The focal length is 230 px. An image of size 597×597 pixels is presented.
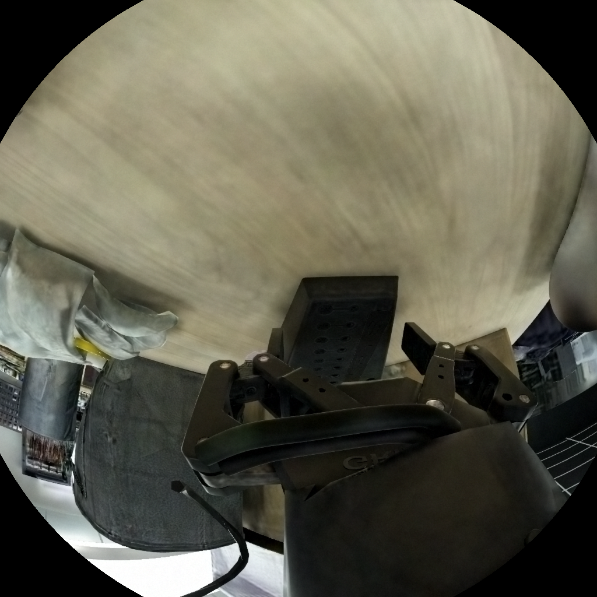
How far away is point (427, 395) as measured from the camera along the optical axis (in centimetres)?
6.9

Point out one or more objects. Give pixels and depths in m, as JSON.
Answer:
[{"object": "crumpled cloth", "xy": [52, 297], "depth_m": 0.077}, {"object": "grey cylinder", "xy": [55, 382], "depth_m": 0.171}]

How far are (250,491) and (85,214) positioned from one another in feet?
1.638

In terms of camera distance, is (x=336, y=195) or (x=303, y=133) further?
(x=336, y=195)

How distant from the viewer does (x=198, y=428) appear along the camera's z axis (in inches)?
2.49

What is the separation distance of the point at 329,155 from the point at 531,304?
29.3 centimetres

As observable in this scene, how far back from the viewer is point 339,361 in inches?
7.08

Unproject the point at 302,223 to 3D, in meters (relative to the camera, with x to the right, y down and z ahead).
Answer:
(0.002, -0.032, 0.094)

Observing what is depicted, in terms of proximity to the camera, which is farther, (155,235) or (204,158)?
(155,235)

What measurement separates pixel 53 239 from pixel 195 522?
15.36 inches

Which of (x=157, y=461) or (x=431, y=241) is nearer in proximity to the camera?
(x=431, y=241)

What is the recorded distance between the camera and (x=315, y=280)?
0.415 feet

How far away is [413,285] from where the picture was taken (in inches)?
5.40

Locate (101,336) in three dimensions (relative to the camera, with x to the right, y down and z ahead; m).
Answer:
(-0.151, 0.029, 0.130)

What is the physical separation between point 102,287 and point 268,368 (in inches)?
4.27

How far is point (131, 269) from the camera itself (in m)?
0.112

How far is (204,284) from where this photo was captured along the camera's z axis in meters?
0.129

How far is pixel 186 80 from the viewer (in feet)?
0.131
